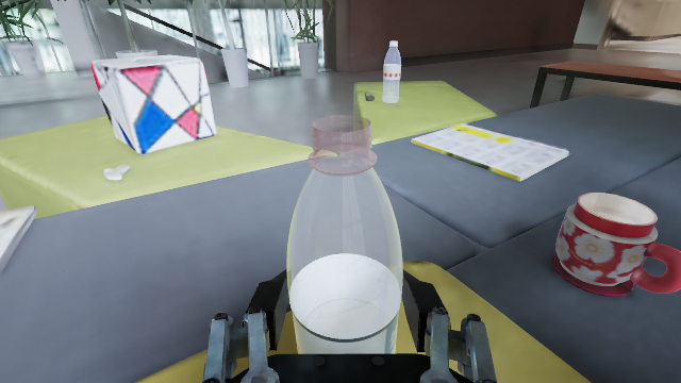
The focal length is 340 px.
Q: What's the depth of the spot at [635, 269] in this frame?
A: 39.6 centimeters
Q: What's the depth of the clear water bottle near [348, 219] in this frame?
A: 14.7 centimeters
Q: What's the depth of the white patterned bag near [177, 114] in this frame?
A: 86.6 centimeters
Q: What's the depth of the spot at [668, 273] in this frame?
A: 36.8 centimeters
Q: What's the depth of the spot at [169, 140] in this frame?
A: 87.3 centimeters
